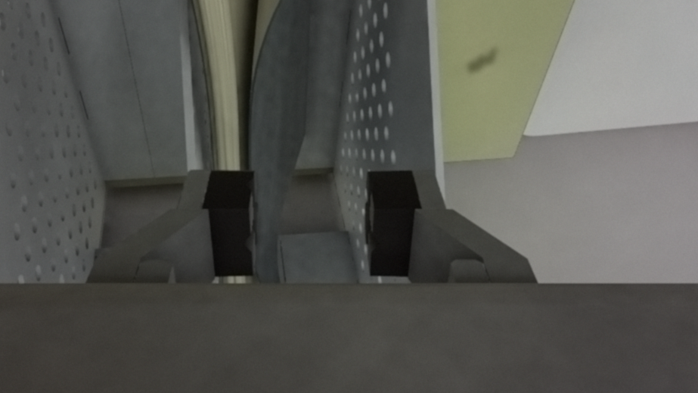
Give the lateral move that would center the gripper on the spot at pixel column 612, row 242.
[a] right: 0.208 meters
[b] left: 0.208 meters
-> a
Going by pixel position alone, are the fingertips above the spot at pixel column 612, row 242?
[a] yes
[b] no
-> a
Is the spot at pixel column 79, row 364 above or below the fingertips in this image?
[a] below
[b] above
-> a
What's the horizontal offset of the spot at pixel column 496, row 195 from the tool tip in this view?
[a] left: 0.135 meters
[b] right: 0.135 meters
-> b
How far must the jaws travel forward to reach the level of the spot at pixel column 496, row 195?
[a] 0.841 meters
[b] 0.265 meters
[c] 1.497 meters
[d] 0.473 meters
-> b
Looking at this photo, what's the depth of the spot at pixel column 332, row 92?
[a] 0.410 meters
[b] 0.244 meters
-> a
